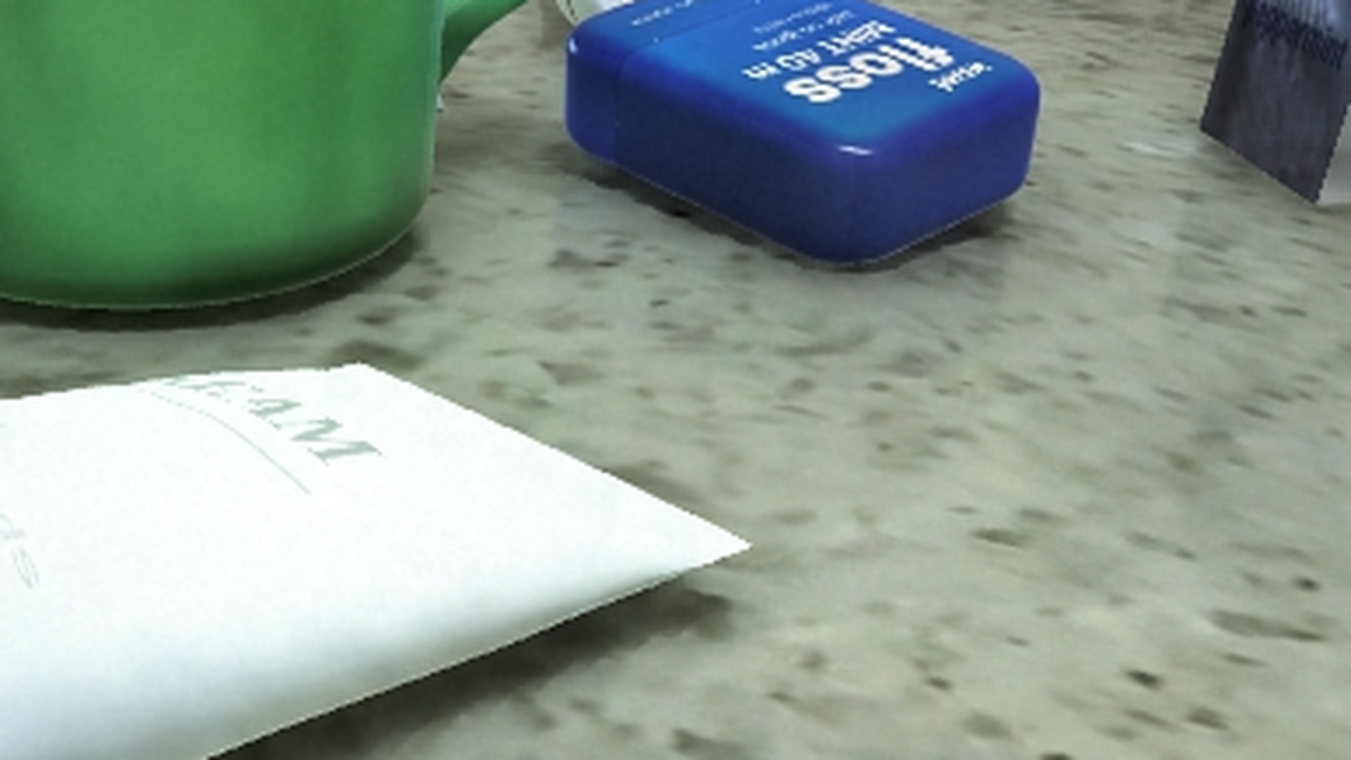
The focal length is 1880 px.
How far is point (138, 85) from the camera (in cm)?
18.2
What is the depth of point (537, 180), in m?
0.246
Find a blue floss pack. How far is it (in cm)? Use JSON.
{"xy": [782, 68], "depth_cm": 23.1}
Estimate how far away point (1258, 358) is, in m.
0.209
